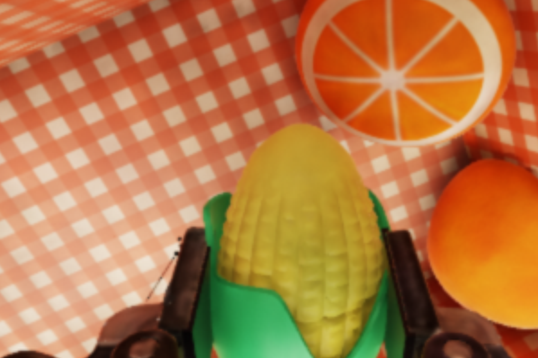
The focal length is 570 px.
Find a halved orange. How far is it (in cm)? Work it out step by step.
Position in the image: (362, 45)
Edges: (295, 48), (515, 48)
Apparent span = 515 - 295 = 220 px
Real span ≈ 5.5 cm
Depth = focal length * real span / apparent span = 570 * 5.5 / 220 = 14.2 cm
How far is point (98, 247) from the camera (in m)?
0.19
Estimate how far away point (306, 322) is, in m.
0.12
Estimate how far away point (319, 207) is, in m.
0.12
